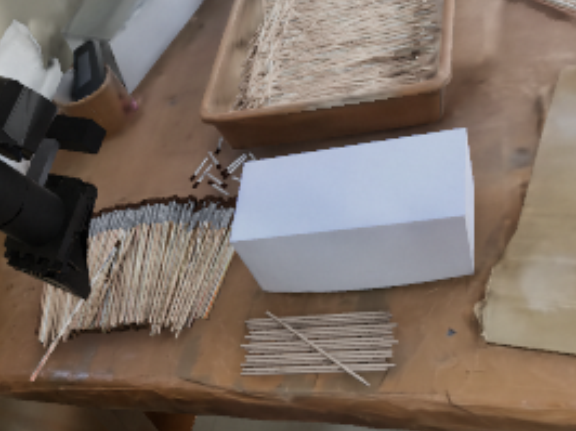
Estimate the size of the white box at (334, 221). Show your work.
Real size ≈ 23.5 cm
Edge pixels: (229, 238), (474, 200)
Size in the image = √((474 - 229)² + (238 - 200)²) = 248 px
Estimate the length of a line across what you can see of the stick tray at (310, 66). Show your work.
Real size ≈ 29.8 cm
Edge pixels: (216, 52), (454, 19)
Size in the image = √((454 - 216)² + (52 - 19)²) = 240 px
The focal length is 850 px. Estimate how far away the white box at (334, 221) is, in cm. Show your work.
Distance from the camera = focal length × real size / size in the image = 850 × 23.5 / 248 = 80.5 cm
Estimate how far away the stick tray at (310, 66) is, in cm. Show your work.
Distance from the camera = focal length × real size / size in the image = 850 × 29.8 / 240 = 105.5 cm
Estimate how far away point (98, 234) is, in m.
1.060
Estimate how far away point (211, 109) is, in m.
1.055
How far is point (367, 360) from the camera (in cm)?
82.5
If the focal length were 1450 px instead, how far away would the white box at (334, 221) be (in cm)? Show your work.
Distance from the camera = focal length × real size / size in the image = 1450 × 23.5 / 248 = 137.4 cm
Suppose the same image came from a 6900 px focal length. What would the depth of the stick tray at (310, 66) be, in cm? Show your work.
Distance from the camera = focal length × real size / size in the image = 6900 × 29.8 / 240 = 856.8 cm
